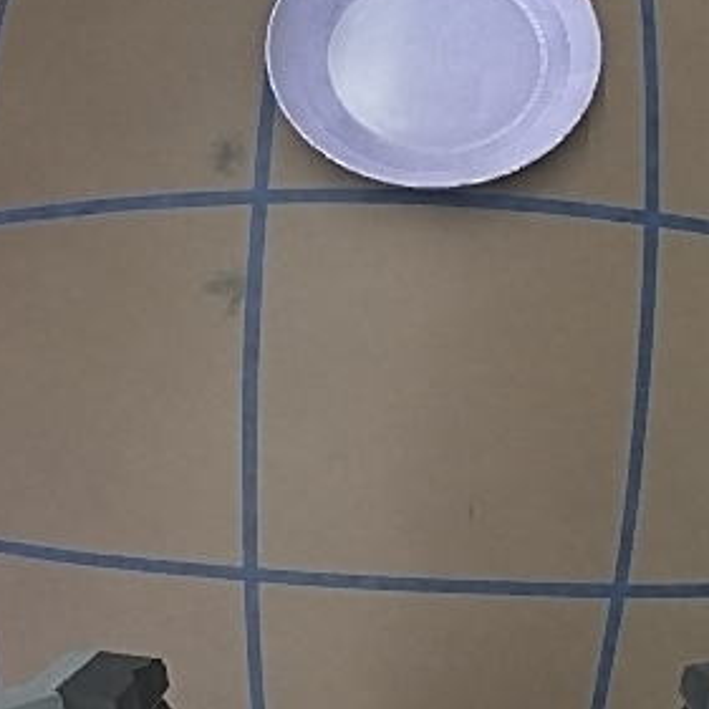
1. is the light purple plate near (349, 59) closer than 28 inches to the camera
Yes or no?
Yes
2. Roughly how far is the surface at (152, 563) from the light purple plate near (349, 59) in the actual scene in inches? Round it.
About 14 inches.
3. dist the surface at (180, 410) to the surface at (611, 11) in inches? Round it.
16 inches
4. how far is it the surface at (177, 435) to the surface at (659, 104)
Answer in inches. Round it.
The distance is about 15 inches.
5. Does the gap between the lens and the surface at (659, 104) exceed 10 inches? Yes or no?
Yes
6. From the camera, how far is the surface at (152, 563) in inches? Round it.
Close to 16 inches.
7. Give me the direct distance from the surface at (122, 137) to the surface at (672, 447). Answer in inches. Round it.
~17 inches
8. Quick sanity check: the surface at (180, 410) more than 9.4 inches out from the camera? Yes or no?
Yes
